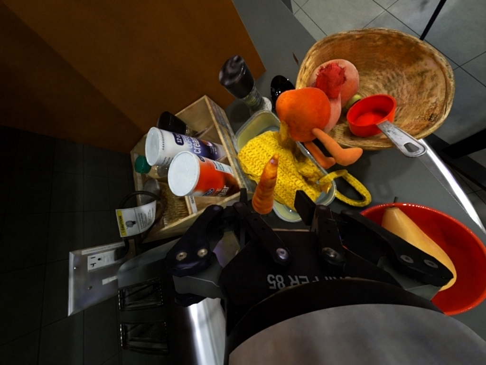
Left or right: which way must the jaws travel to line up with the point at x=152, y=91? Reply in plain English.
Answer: My answer: left.
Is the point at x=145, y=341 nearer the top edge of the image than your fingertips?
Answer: No.
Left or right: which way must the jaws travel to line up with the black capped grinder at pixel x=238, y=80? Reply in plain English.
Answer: My answer: left.
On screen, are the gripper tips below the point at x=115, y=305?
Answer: No.
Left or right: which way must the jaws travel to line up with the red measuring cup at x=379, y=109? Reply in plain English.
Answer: My answer: right.
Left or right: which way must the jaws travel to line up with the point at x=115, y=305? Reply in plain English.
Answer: My answer: left.
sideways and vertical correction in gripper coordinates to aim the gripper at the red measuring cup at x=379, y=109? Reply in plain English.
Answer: Shift 0.204 m right and 0.106 m up.
